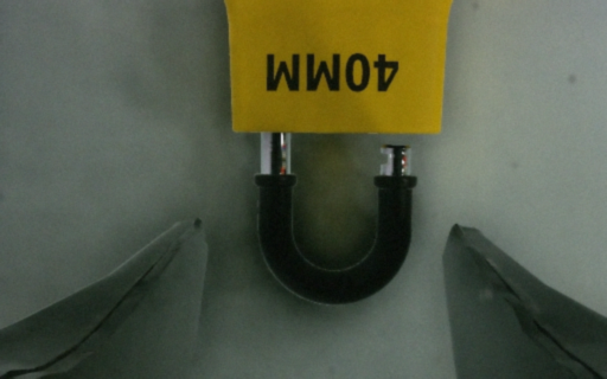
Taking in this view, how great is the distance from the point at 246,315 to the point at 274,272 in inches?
0.69

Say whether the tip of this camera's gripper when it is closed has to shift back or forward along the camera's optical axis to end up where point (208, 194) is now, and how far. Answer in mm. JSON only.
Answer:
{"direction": "forward", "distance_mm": 22}

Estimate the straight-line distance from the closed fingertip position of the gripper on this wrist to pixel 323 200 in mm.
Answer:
21

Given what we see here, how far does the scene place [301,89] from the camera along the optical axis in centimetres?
13.8

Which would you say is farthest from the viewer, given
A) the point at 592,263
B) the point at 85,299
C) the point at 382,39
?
the point at 592,263

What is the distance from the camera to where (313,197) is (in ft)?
0.54

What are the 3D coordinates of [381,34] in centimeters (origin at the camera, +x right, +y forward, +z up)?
(1.5, 13.7, 3.0)

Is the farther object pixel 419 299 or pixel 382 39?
pixel 419 299

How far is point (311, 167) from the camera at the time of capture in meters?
0.16

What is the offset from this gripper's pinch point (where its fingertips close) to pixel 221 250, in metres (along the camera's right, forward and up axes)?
(-0.023, 0.022, -0.009)

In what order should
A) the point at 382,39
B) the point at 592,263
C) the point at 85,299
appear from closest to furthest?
the point at 85,299 → the point at 382,39 → the point at 592,263

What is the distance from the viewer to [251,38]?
0.14m

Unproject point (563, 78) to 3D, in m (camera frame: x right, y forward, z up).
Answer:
(0.061, 0.162, 0.026)

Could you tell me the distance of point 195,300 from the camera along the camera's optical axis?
14.0cm

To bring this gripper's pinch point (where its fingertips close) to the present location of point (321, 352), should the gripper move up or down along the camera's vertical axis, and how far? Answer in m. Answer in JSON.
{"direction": "down", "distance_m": 0.032}

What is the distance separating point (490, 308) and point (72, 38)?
0.382ft

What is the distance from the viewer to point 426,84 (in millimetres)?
139

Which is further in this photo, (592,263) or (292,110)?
(592,263)

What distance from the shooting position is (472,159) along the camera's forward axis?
162 millimetres

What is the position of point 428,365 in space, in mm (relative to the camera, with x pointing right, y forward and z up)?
(29, 161, -41)

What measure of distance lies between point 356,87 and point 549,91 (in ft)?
0.17

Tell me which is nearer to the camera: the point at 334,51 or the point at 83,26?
the point at 334,51

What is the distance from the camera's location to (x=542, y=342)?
85mm

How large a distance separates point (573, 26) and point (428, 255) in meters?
0.06

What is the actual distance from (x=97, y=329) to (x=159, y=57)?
3.64 inches

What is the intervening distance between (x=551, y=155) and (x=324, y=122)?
0.192 feet

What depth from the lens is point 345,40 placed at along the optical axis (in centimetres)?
13.7
